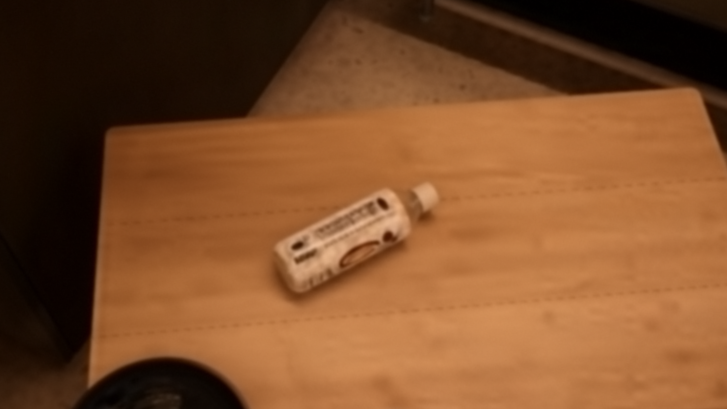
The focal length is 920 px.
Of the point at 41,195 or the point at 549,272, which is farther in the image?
the point at 41,195

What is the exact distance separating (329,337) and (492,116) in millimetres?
387

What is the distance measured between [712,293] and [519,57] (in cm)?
89.8

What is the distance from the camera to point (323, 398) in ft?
3.370

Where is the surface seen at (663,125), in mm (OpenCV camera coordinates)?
(402, -106, 1236)

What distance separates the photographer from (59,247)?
4.443 ft

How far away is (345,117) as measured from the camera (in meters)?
1.239

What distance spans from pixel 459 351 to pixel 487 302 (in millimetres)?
72

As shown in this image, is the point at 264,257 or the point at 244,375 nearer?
the point at 244,375

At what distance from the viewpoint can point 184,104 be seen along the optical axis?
1544 millimetres

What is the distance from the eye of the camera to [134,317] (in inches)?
42.45

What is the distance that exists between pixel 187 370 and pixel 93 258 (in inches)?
20.75

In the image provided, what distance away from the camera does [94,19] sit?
121.3 cm

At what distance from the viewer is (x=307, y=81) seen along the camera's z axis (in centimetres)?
185.6

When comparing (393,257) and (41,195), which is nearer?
(393,257)

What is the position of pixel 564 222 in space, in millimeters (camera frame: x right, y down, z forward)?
(251, 22, 1153)

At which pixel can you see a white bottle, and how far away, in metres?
[372,223], 1.078 metres

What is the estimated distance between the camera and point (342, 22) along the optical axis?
1943 millimetres
